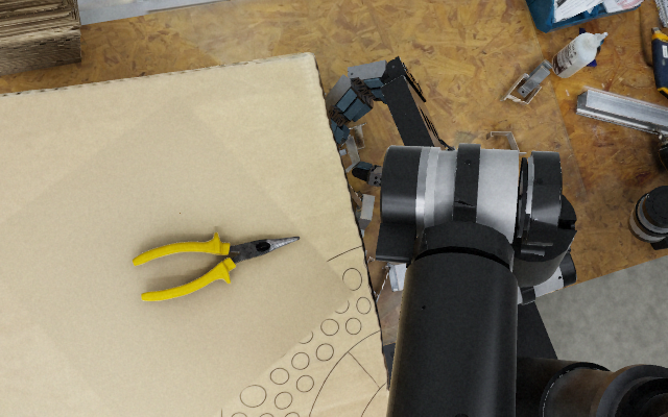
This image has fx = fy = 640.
> For this image, is the silver aluminium bar at <622, 107> less than 50 cm away from the camera?
No.
> Estimate depth: the white glue bottle at <561, 60>. I need it in cm. No need to be exact.
Approx. 115 cm.
> How much larger is the depth of the bent metal clip at <355, 156> than that of the yellow handled pliers at <246, 250>? I need it in cm. No need to be exact.
Approx. 25 cm.
> Pick the farther one: the spot at <364, 102> or the spot at <316, 393>.
The spot at <364, 102>.
> Please tell me the depth of the spot at <159, 319> as seen from the camera. I need it in cm. No need to be exact.
Approx. 68 cm.
> Let me know the depth of the spot at <399, 175>. I need it in cm. No need to be exact.
Approx. 49 cm.
